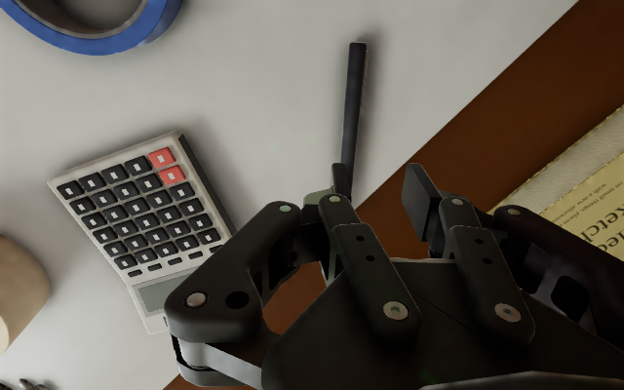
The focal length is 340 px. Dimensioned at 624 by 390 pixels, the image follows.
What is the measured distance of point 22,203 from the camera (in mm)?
244

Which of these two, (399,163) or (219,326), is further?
(399,163)

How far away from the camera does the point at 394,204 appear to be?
259mm

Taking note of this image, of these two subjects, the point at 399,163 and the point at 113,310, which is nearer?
the point at 399,163

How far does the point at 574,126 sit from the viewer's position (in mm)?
231

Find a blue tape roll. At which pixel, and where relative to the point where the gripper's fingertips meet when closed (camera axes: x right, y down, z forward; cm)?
[34,12], offset (-16.4, -8.0, -0.9)

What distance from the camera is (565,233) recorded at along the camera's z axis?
11.2 cm

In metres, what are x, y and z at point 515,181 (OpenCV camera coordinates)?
(0.149, -0.010, 0.251)

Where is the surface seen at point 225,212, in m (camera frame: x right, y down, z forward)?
(-0.062, 0.012, 0.245)

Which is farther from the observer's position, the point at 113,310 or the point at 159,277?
the point at 113,310

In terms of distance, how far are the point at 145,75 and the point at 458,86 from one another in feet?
0.615

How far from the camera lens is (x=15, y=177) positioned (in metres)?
0.234

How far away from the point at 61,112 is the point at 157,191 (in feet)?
0.242

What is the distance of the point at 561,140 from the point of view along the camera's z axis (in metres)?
0.236

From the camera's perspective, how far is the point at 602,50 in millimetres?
207

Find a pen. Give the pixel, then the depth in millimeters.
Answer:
(353, 71), 193 millimeters

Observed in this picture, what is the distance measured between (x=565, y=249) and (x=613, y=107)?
185 millimetres

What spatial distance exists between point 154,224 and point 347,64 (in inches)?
6.45

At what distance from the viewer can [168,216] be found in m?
0.231
